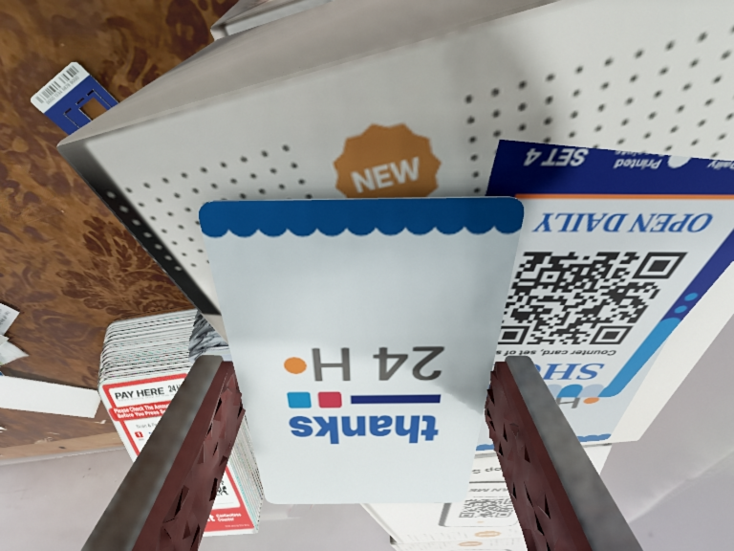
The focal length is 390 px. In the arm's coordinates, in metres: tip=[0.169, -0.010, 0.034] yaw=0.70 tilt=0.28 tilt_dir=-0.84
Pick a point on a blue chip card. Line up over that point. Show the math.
Blue chip card: pixel (62, 84)
Spot straight below the gripper: (363, 323)
Error right in the picture ≈ -0.172 m
Error up in the picture ≈ -0.003 m
Picture right, in the arm's axes = (cos(yaw), sin(yaw)) = (cos(0.70), sin(0.70)) = (0.765, 0.644)
Picture up, in the arm's axes = (-sin(yaw), cos(yaw)) = (-0.644, 0.765)
Move = error right × picture right + error up × picture up = -0.172 × (0.765, 0.644) + (-0.003) × (-0.644, 0.765) = (-0.130, -0.113) m
Target = tip + move = (0.169, -0.010) + (-0.130, -0.113) = (0.039, -0.123) m
Length of the move = √((-0.130)² + (-0.113)²) = 0.172 m
Lined up before the move (within 0.02 m)? 0.172 ≥ 0.02, so no
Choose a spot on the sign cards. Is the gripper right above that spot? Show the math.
Sign cards: pixel (183, 352)
Spot straight below the gripper: (363, 323)
Error right in the picture ≈ -0.167 m
Error up in the picture ≈ -0.226 m
Picture right, in the arm's axes = (cos(yaw), sin(yaw)) = (cos(0.70), sin(0.70)) = (0.765, 0.644)
Picture up, in the arm's axes = (-sin(yaw), cos(yaw)) = (-0.644, 0.765)
Move = error right × picture right + error up × picture up = -0.167 × (0.765, 0.644) + (-0.226) × (-0.644, 0.765) = (0.018, -0.280) m
Target = tip + move = (0.169, -0.010) + (0.018, -0.280) = (0.187, -0.290) m
Length of the move = √(0.018² + (-0.280)²) = 0.281 m
Lined up (within 0.02 m)? 0.281 ≥ 0.02, so no
